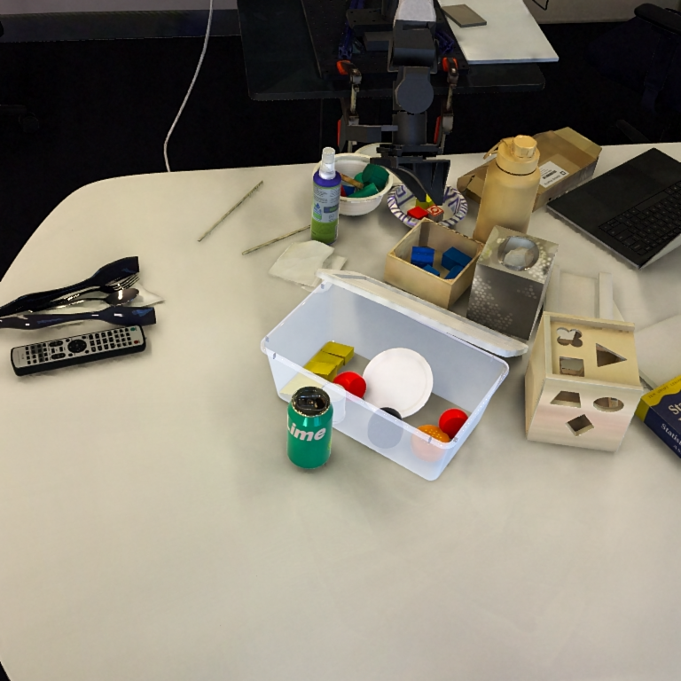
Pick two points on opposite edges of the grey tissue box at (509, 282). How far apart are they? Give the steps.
Real size ≈ 16.6 cm
Opposite edges: (495, 329), (524, 234)
Apparent size = sqrt((524 - 495)^2 + (329 - 234)^2) = 99 px
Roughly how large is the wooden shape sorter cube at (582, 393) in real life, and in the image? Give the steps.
Real size ≈ 19.6 cm
Opposite edges: (575, 446), (593, 317)
Apparent size = sqrt((593 - 575)^2 + (446 - 317)^2) = 130 px
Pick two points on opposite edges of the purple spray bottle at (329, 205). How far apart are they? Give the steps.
Real size ≈ 4.9 cm
Opposite edges: (312, 204), (339, 206)
Apparent size = sqrt((339 - 312)^2 + (206 - 204)^2) = 27 px
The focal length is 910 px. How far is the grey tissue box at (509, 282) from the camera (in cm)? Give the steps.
Distance = focal length * real size / apparent size = 910 * 16.6 / 99 = 152.6 cm
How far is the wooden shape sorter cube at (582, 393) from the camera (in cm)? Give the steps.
Distance = focal length * real size / apparent size = 910 * 19.6 / 130 = 137.2 cm
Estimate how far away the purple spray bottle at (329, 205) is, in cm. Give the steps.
Distance = focal length * real size / apparent size = 910 * 4.9 / 27 = 165.1 cm
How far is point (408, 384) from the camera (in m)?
1.40
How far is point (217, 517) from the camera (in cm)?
126.1
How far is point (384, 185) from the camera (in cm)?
174.6
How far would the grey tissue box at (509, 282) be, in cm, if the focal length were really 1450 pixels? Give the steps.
Distance = focal length * real size / apparent size = 1450 * 16.6 / 99 = 243.1 cm
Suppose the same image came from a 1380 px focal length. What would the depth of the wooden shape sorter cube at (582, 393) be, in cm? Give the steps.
Distance = focal length * real size / apparent size = 1380 * 19.6 / 130 = 208.1 cm
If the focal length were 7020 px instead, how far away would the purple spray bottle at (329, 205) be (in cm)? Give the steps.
Distance = focal length * real size / apparent size = 7020 * 4.9 / 27 = 1274.0 cm
